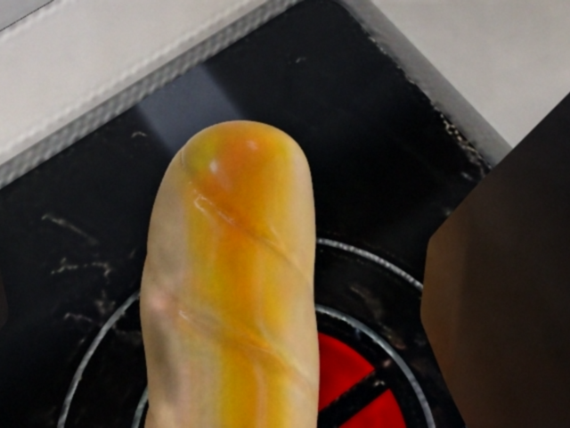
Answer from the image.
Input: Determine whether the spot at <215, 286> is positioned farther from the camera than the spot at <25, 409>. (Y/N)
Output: N
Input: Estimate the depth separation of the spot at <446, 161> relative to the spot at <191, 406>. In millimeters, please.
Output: 42
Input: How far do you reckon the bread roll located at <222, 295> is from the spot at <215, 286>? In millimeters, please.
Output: 2
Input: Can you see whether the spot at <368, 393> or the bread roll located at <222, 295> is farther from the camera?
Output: spot at <368, 393>
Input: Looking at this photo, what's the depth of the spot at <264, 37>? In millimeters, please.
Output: 147
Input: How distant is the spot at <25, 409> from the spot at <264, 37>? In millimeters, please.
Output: 101
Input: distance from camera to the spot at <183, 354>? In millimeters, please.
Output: 95
